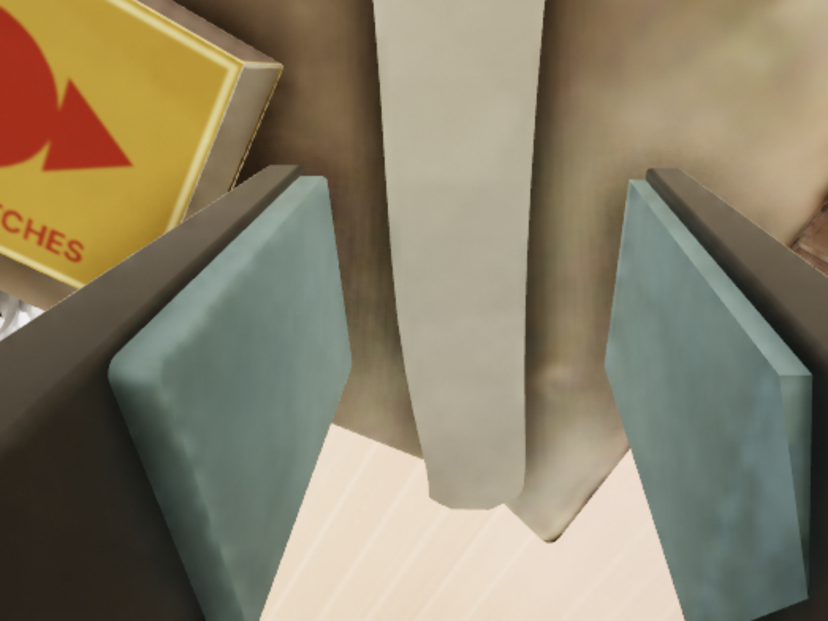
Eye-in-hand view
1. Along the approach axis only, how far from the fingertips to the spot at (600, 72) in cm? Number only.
1.4
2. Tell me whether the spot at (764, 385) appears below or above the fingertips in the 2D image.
below
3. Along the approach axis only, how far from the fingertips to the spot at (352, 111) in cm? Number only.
1.3
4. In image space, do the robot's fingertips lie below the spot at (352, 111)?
yes
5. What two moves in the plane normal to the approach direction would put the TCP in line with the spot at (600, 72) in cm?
right 1.7 / up 2.4
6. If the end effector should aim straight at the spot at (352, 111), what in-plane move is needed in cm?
left 1.7 / up 1.9
